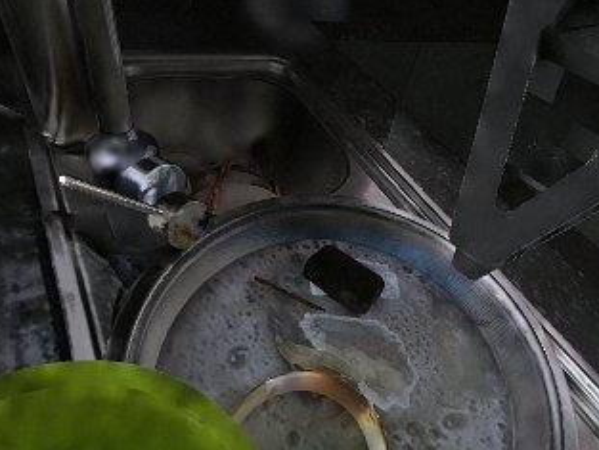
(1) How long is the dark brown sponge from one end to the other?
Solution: 77 mm
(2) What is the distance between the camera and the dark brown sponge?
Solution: 405 mm
